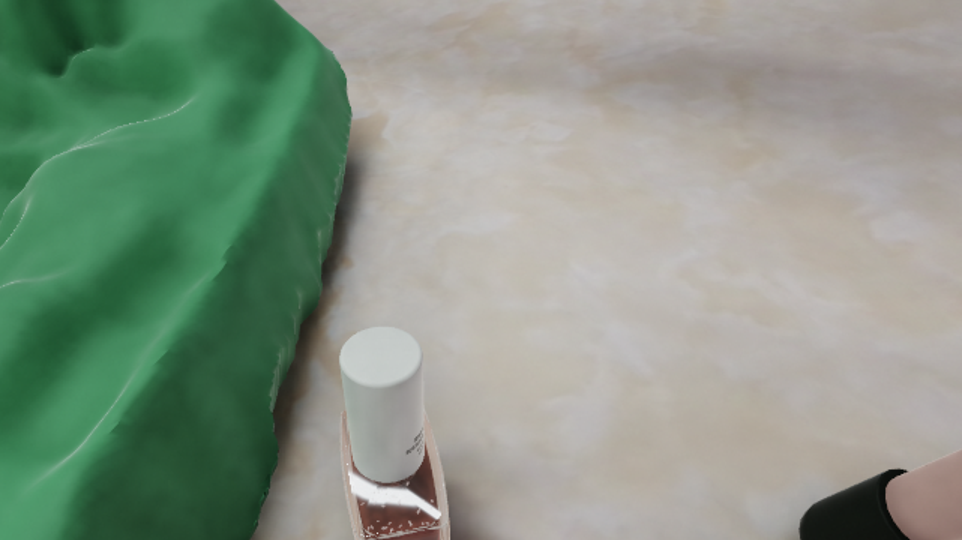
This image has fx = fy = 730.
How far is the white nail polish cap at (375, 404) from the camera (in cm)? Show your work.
Actual size ≈ 1.5 cm
Edges: (345, 405), (423, 404)
Size in pixels = √((423 - 345)² + (405 - 404)²) = 78 px
Distance = focal length × actual size / size in pixels = 730 × 1.5 / 78 = 14.0 cm
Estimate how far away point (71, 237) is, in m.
0.186
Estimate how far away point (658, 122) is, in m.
0.305
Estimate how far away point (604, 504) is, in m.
0.184
